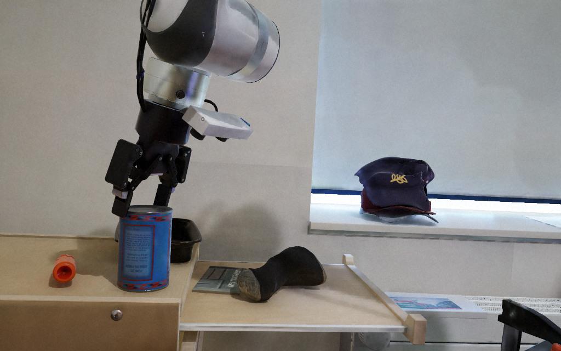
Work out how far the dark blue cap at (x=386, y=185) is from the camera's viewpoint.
1135 millimetres.

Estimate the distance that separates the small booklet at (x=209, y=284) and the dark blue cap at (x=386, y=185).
564 millimetres.

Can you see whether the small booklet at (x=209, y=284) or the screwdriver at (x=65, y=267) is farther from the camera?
The small booklet.

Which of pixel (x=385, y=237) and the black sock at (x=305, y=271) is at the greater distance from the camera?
Pixel (x=385, y=237).

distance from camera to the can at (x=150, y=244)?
615 millimetres.

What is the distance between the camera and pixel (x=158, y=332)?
573 millimetres.

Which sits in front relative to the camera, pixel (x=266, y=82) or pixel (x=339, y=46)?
Pixel (x=266, y=82).

